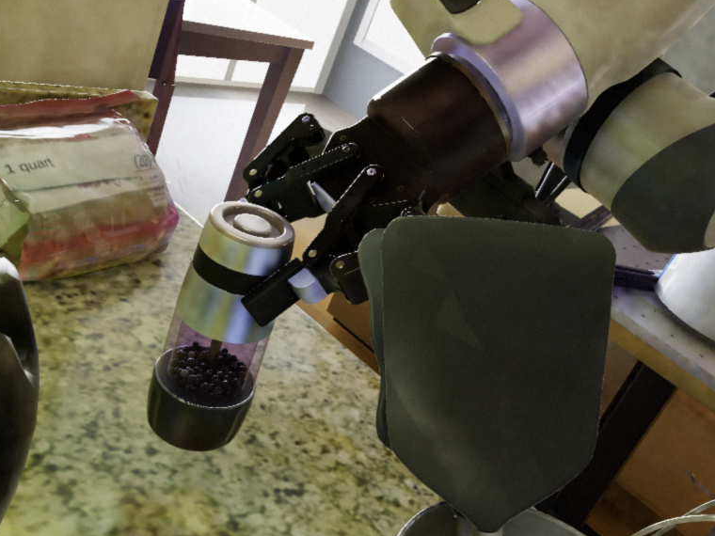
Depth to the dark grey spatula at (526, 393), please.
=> 268 mm
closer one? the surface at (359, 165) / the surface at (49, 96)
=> The surface at (359, 165)
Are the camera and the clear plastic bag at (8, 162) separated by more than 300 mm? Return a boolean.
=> True
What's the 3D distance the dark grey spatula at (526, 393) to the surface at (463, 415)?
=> 23 mm
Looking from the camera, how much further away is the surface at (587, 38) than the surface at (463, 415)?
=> 165 mm
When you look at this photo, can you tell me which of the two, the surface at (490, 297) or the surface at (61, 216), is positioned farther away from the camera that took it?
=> The surface at (61, 216)
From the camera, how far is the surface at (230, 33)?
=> 2266 mm
